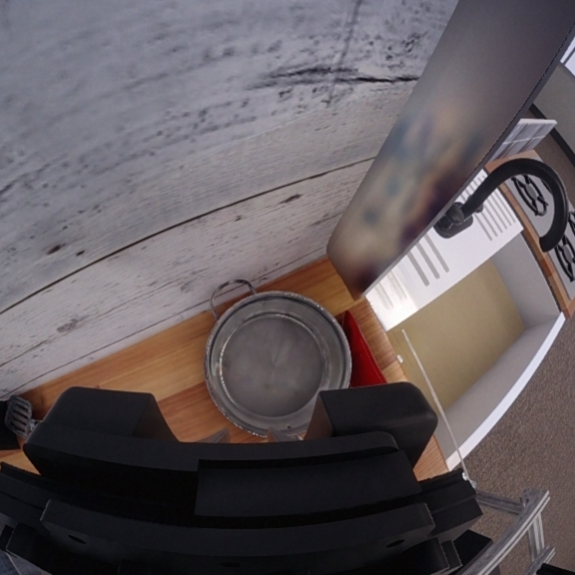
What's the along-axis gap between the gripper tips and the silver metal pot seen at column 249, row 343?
~82 mm
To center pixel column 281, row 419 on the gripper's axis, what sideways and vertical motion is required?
23 mm right, 38 mm down
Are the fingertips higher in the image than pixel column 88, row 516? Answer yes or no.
Yes
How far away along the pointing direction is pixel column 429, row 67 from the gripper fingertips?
~9 mm
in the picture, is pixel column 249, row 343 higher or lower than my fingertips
Higher
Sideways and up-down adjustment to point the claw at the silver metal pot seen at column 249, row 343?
1 mm right, 6 mm up
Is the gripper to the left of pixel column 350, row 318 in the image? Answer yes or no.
Yes
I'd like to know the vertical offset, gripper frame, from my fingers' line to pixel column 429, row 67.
184 mm up
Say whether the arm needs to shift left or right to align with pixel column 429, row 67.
Right
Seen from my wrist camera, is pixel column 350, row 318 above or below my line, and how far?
22 mm up
